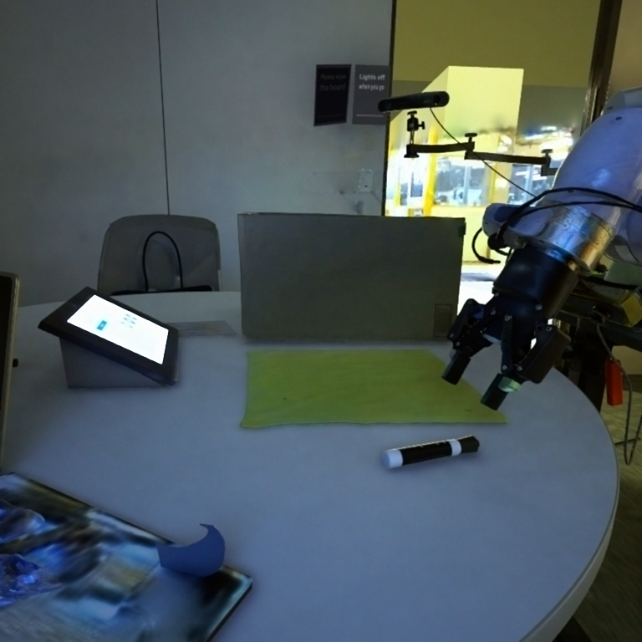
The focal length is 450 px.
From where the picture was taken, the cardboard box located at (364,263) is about 923 mm away.
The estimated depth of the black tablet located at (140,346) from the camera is 755 mm.
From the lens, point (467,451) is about 520 mm away.
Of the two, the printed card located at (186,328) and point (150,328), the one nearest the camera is point (150,328).
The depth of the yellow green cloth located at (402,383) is 730 mm.
